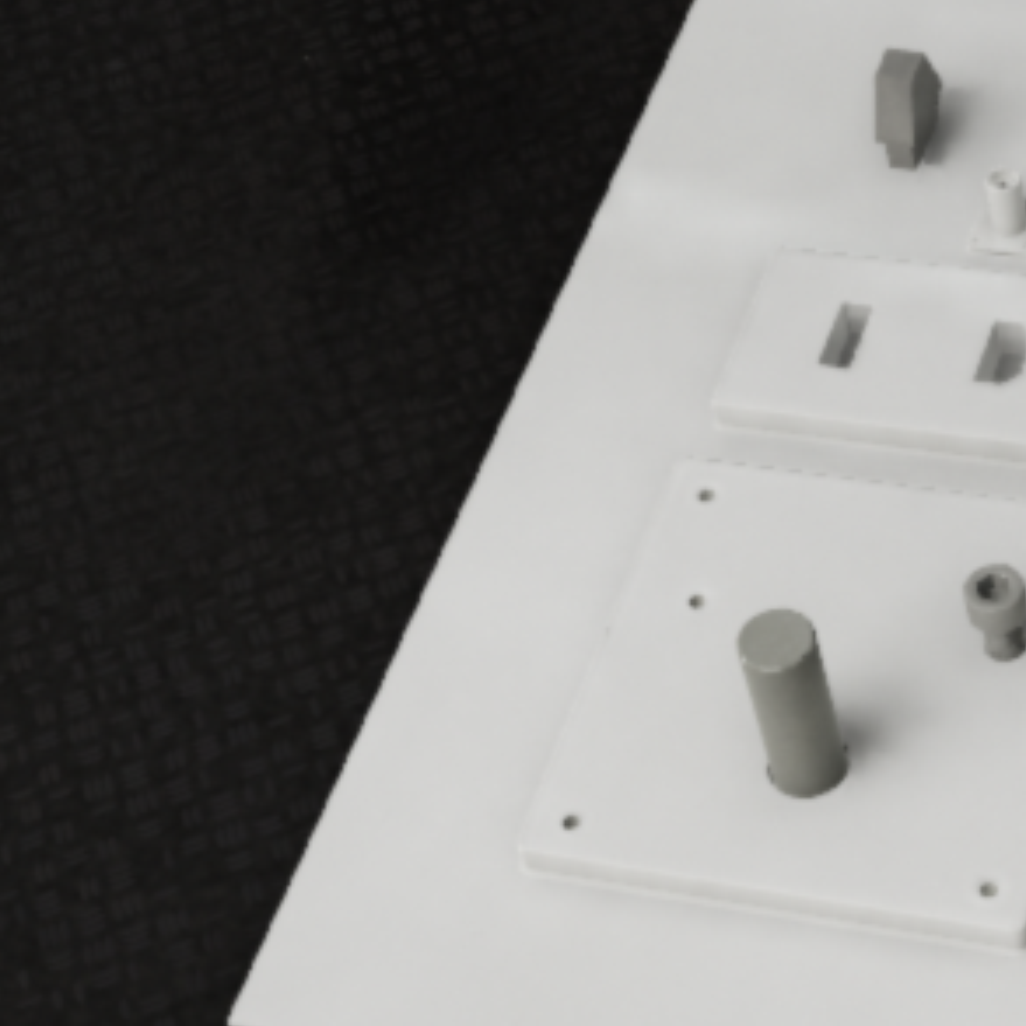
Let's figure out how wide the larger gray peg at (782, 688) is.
1.6 cm

